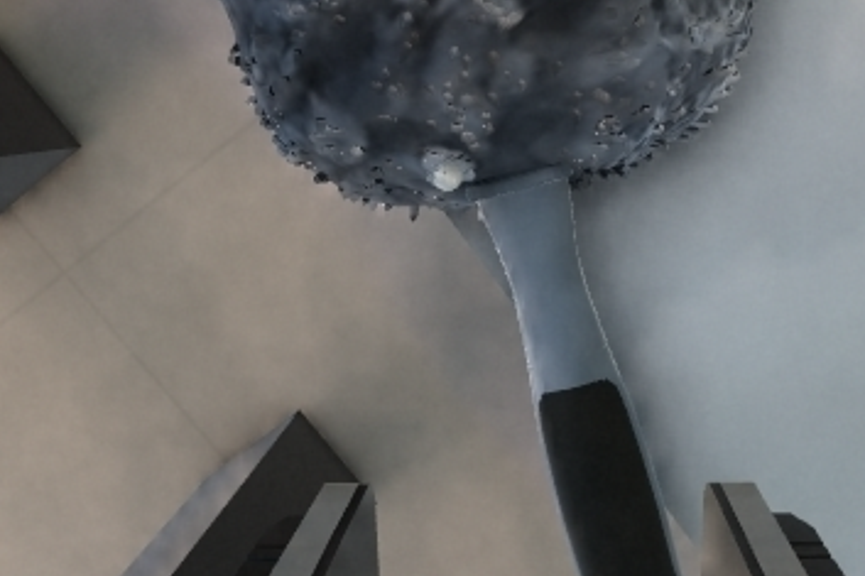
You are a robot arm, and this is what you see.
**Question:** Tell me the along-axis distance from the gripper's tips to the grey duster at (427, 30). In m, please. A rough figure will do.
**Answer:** Roughly 0.06 m.

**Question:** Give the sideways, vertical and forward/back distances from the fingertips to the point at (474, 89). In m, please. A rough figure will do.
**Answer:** Move 0.01 m to the left, 0.07 m up and 0.07 m forward.

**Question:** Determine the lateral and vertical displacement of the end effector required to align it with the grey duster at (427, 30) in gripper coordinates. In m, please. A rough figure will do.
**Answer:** In the tool frame, pointing the fingers straight at the grey duster at (427, 30) calls for a shift of 0.02 m to the left and 0.08 m up.

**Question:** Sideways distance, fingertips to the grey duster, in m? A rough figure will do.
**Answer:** For the grey duster: 0.02 m to the left.

